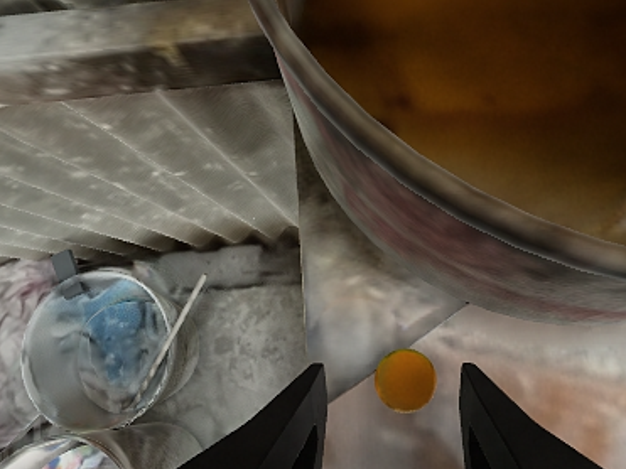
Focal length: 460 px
Q: From this vantage point, how far off is the round container seen at (x=49, y=321)? (in metres) Digits only.
A: 0.879
Q: what's the real distance the round container seen at (x=49, y=321) to the orange bottle cap seen at (x=400, y=390)
(in metres) Digits only.
A: 0.896
Q: Of the orange bottle cap seen at (x=400, y=390) and pixel (x=233, y=22), which has the smaller depth?
A: orange bottle cap seen at (x=400, y=390)
Q: Along the viewing direction, how far away is pixel (x=159, y=321)? (in metres) Digits only.
A: 0.890
Q: Does pixel (x=144, y=17) lie farther from the camera than pixel (x=9, y=203)?
A: No
Q: Distance of pixel (x=422, y=287) from the lens? (in metres) Digits only.
A: 0.137
